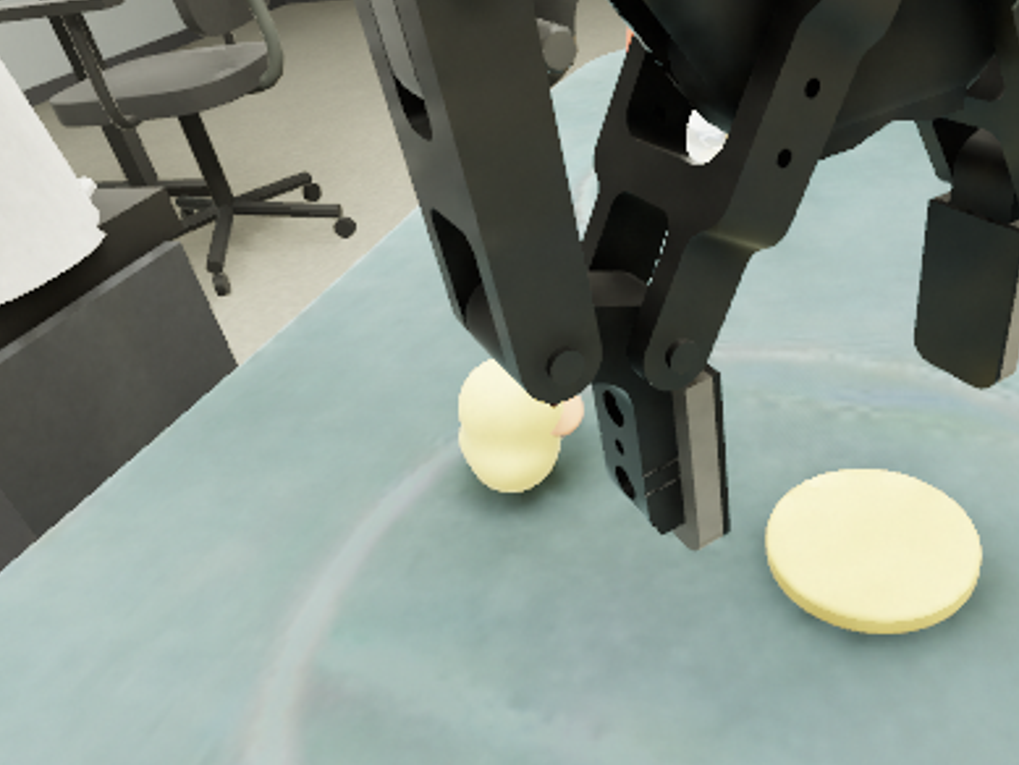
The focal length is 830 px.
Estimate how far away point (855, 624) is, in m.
0.18
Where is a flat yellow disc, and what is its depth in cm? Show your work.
Location: (910, 577)
Edge pixels: (768, 551), (979, 551)
Size in the image = 979 - 768 = 211 px
True size ≈ 4.7 cm
Depth = focal length * true size / size in the image = 830 * 4.7 / 211 = 18.5 cm
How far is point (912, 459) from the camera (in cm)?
22.6
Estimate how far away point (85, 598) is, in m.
0.22
